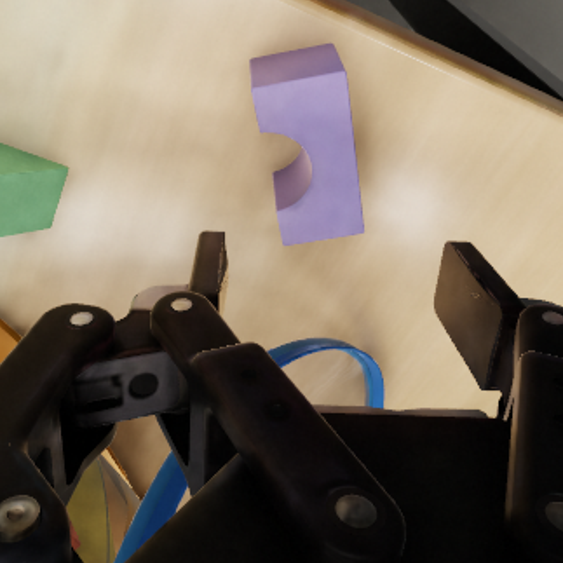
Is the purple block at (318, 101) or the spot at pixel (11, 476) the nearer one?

The spot at pixel (11, 476).

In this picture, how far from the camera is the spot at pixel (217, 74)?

25.8cm.

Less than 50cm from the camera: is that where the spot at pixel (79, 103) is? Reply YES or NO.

YES.

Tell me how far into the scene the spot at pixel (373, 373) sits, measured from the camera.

36.1cm.

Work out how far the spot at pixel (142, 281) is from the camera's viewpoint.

32.7cm.

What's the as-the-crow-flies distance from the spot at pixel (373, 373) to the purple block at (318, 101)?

18.3cm.

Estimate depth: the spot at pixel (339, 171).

24.9cm.

